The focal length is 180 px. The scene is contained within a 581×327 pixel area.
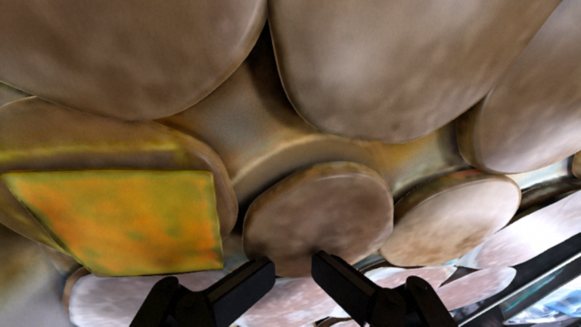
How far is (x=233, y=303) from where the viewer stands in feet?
0.312

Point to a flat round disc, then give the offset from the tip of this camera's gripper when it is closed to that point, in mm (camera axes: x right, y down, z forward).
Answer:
(488, 288), offset (232, 87, 81)

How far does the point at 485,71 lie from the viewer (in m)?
0.072

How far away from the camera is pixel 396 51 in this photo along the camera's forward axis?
0.062 m

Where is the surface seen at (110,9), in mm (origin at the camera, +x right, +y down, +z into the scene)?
(-47, -40, 48)

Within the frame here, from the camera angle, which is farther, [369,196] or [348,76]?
[369,196]

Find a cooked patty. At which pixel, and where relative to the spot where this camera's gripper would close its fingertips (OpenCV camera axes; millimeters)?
(458, 219), offset (114, -22, -9)

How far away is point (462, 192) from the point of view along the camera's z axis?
0.369ft

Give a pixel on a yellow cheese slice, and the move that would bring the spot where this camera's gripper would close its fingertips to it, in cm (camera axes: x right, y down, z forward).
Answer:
(88,210), offset (-8.9, -4.0, -5.7)

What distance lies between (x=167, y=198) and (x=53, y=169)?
4.0 centimetres

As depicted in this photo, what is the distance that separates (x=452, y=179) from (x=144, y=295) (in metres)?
0.213

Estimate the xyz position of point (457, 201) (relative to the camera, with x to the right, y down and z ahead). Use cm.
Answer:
(10.6, 2.4, 11.7)

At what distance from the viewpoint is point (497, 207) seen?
0.125 metres

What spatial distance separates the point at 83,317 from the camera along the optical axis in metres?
0.129

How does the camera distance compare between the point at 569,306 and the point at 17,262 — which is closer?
the point at 17,262

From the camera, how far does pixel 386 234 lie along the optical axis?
0.408 feet

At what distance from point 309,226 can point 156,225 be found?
0.260 feet

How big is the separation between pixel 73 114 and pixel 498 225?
0.250 metres

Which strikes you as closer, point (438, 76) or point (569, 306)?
point (438, 76)

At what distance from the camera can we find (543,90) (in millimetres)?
80
